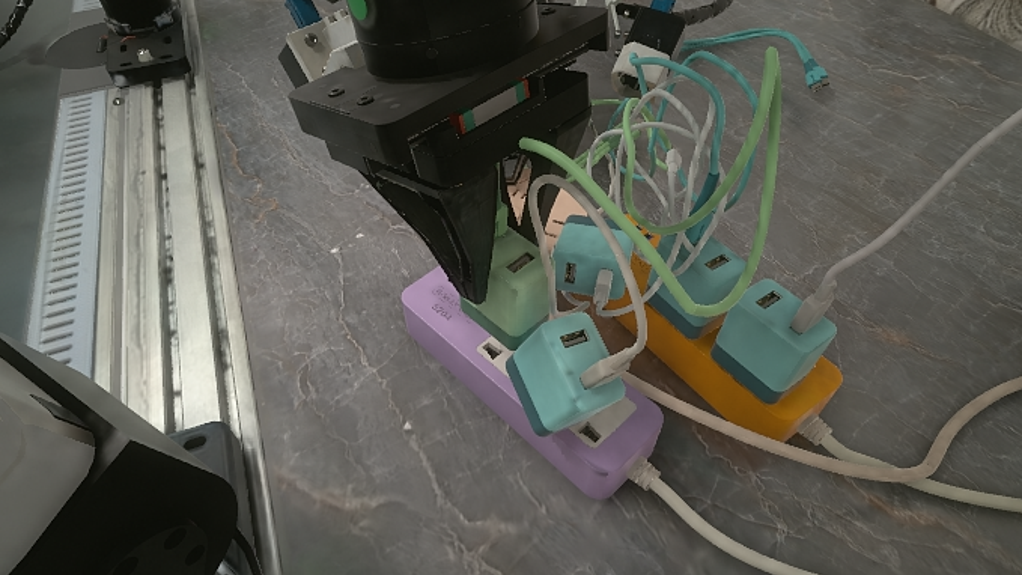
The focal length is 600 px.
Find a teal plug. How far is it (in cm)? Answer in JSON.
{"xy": [542, 372], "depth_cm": 25.1}
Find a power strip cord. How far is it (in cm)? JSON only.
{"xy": [890, 476], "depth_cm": 27.3}
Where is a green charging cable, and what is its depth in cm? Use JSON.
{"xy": [771, 77], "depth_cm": 18.9}
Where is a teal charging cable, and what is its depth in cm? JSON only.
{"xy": [670, 65], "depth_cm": 28.8}
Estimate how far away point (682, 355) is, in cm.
33.0
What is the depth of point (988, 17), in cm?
60.1
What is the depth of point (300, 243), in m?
0.426
